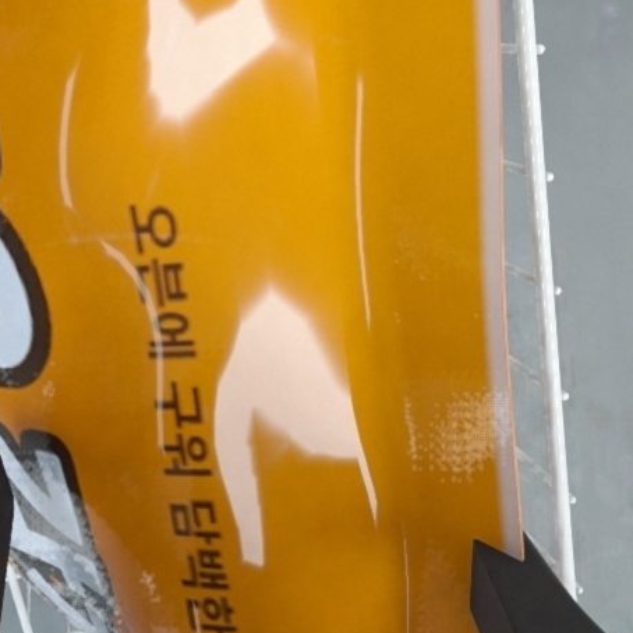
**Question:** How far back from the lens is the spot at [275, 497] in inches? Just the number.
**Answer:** 4.3

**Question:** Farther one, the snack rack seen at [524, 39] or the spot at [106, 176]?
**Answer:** snack rack seen at [524, 39]

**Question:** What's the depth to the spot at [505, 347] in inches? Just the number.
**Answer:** 3.5

